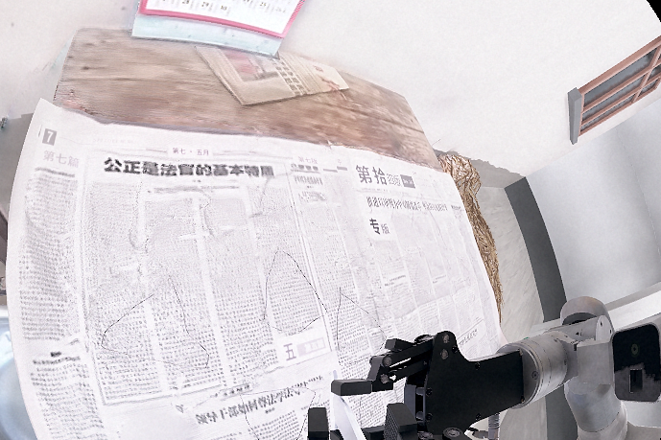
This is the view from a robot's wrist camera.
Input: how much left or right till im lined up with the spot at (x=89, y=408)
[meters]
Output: My estimate is 0.196 meters left.
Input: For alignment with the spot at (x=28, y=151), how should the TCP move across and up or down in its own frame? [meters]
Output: Aligning the claw with the spot at (x=28, y=151) in gripper coordinates takes 0.274 meters left and 0.157 meters up.
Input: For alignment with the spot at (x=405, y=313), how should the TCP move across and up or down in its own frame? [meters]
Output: It's 0.115 meters right and 0.015 meters down in the gripper's frame.
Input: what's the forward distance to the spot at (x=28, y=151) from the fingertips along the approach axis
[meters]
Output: It's 0.048 meters.
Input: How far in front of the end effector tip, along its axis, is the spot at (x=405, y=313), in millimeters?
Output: Approx. 271 millimeters.
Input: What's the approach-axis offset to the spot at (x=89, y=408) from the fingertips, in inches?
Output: 2.0 inches from the fingertips.
